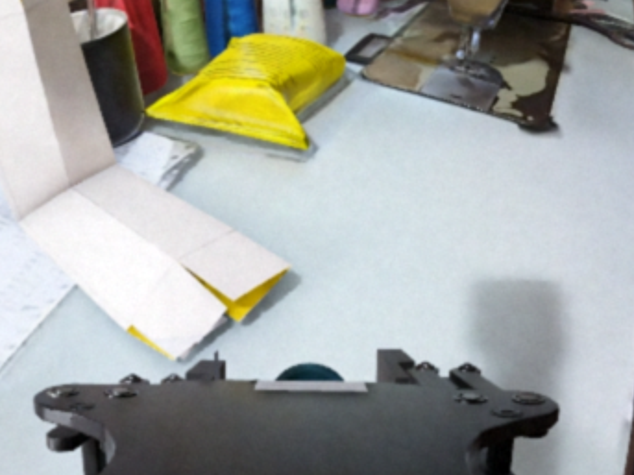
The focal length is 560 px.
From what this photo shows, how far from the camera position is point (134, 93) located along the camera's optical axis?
0.420m

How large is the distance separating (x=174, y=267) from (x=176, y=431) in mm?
237

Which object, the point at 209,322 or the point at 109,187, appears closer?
the point at 209,322

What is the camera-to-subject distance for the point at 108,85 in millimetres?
392

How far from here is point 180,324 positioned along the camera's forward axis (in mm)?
289

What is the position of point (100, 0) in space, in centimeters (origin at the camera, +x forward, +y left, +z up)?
(42.0, 17.8, 19.9)

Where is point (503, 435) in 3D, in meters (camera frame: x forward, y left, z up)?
(0.077, -0.028, -0.029)

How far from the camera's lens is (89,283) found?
1.032ft

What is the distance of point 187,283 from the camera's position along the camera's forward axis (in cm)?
29.8

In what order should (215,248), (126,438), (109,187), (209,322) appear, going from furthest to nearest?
(109,187)
(215,248)
(209,322)
(126,438)

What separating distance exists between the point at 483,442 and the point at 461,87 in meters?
0.475

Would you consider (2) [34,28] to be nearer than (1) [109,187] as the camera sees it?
Yes

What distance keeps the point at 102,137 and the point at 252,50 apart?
0.141 meters

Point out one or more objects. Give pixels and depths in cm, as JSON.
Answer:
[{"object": "blue thread cone", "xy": [230, 2], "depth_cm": 49.3}]

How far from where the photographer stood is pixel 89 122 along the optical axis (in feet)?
1.220

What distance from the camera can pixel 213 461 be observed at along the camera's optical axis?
6.2cm

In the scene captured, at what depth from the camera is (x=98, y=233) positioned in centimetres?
33.6

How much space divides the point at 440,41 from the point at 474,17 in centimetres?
10.9
